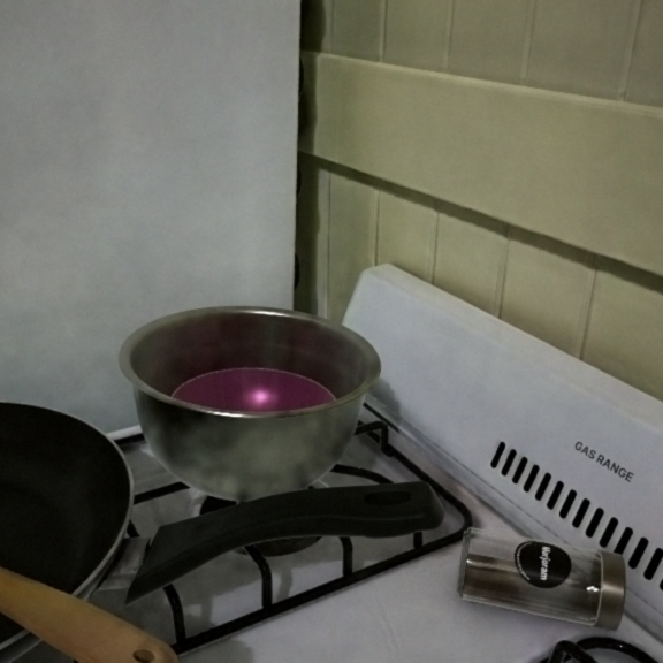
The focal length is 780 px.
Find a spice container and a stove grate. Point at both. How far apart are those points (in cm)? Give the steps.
Spice container: at (564, 588), depth ≈ 44.6 cm
Stove grate: at (169, 592), depth ≈ 45.0 cm
Difference in the image plane ≈ 22.7 cm
Depth difference = 45.0 − 44.6 = 0.4 cm
Total distance = √(difference in the image plane² + depth difference²) = √(22.7² + 0.4²) = 22.7 cm
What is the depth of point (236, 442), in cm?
46.7
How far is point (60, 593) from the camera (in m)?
0.374
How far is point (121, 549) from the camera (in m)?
0.436
